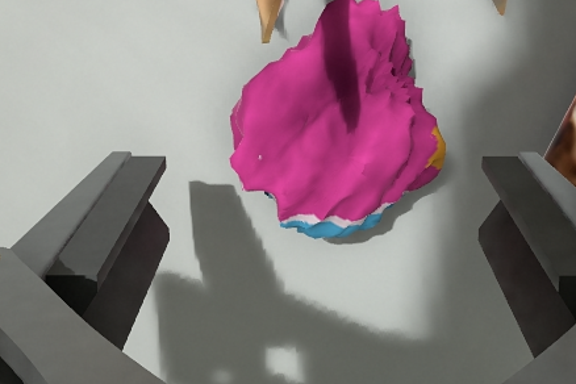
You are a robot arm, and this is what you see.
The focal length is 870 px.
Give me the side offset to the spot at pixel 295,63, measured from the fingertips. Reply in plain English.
I'd say 0.006 metres to the left.
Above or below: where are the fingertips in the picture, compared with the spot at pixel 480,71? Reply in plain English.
The fingertips appear below the spot at pixel 480,71 in the picture.
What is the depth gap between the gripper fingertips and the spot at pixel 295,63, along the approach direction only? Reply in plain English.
The spot at pixel 295,63 is 0.007 metres ahead.
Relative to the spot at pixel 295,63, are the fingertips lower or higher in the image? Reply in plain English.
In the image, the fingertips appear lower than the spot at pixel 295,63.
